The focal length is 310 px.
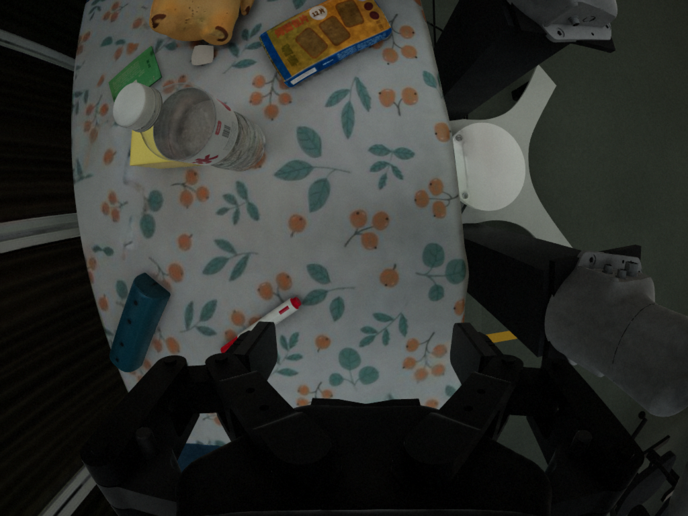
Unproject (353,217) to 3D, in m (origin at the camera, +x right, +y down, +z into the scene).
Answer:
(0.011, -0.049, 0.375)

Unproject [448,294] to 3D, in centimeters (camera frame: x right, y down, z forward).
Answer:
(13.4, 4.7, 38.4)

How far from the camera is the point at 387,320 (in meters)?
0.397

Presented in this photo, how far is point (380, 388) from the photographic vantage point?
418mm

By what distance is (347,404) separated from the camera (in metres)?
0.081

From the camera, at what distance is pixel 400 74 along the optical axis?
1.105ft

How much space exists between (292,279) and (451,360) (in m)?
0.280

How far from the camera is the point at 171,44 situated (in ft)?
1.095

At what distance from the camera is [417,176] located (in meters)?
0.361

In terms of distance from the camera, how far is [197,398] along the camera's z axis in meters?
0.094

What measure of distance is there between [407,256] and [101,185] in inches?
18.70

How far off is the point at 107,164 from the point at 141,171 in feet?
0.251

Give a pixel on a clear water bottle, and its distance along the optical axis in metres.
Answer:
(205, 118), 0.203 metres

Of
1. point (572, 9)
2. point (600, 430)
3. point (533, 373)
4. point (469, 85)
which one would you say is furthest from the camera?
point (469, 85)

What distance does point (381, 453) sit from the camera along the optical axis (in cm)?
6.0

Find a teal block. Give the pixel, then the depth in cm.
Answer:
(151, 302), 37.0 cm

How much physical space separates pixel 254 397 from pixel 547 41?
0.587 metres

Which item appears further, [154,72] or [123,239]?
[123,239]
